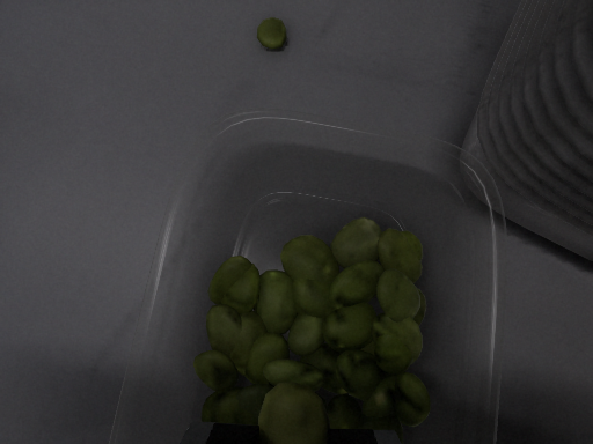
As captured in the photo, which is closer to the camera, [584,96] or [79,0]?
[584,96]

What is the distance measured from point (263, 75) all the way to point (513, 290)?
0.491 feet

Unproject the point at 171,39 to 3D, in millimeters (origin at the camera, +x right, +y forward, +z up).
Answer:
(-58, 172, 85)

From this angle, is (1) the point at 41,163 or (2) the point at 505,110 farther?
(1) the point at 41,163

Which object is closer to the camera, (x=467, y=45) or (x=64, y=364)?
(x=64, y=364)

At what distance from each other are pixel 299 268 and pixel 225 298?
32 mm

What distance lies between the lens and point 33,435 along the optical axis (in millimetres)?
142

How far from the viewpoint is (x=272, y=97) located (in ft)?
0.56

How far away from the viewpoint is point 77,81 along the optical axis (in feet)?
0.55

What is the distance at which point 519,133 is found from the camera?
0.11 m

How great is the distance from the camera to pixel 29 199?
157mm

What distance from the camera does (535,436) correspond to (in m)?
0.15

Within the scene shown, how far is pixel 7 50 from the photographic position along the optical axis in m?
0.17

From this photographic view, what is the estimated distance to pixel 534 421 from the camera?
0.508 feet

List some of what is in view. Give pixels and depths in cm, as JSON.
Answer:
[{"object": "bean", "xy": [273, 289], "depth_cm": 14.7}]

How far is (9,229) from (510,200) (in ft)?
0.68

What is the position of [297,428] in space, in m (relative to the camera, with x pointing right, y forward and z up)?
(0.000, 0.075, -0.042)
